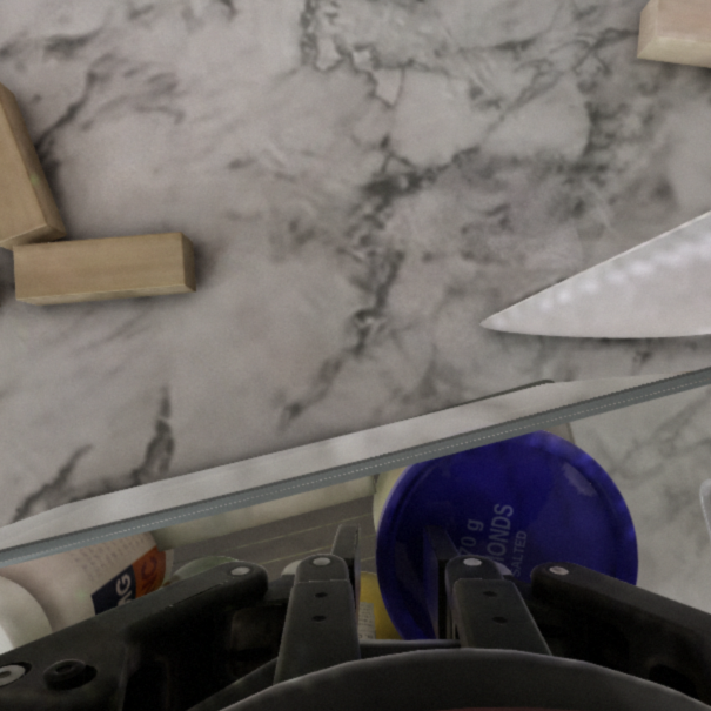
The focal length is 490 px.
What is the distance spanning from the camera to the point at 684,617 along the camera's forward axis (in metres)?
0.085

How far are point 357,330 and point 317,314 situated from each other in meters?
0.021

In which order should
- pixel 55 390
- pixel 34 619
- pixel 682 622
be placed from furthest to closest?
pixel 55 390 → pixel 34 619 → pixel 682 622

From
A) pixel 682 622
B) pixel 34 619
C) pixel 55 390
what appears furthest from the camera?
pixel 55 390

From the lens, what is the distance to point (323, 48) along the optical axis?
246mm

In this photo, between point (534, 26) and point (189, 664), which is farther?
point (534, 26)

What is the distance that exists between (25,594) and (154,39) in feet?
0.815

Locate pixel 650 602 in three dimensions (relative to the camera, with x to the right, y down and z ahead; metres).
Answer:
(0.057, 0.047, 0.092)

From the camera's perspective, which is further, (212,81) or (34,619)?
(212,81)

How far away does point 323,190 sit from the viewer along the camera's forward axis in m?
0.241

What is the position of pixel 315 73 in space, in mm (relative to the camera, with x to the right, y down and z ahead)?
(-20, -140, 245)

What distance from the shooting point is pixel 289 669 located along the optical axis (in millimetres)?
63

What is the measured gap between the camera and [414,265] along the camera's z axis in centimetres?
23.8

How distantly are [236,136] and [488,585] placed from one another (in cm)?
23.0

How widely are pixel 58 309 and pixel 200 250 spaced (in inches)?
2.87

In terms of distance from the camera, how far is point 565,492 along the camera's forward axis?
0.162 metres

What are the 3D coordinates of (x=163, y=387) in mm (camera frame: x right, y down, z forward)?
(-91, 15, 235)

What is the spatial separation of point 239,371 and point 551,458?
14.4 cm

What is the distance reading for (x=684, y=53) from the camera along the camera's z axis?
238 mm

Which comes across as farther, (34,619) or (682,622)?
(34,619)

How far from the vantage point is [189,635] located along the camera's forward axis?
103 millimetres

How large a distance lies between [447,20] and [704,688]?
28.1cm

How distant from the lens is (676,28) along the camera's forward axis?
0.756 ft
